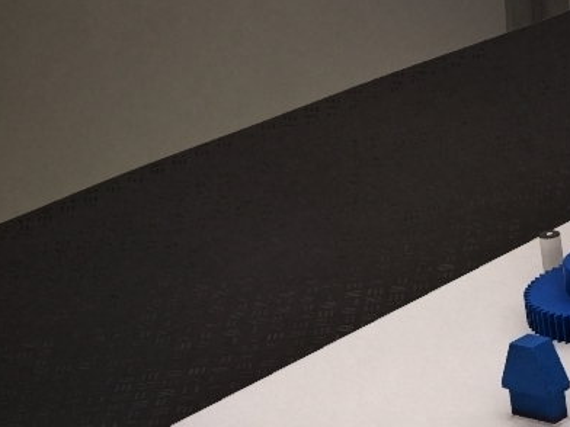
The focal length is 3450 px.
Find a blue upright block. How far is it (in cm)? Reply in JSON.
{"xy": [532, 359], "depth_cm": 108.6}
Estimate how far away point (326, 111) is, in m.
1.461
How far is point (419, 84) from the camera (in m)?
1.481
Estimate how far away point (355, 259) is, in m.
1.283
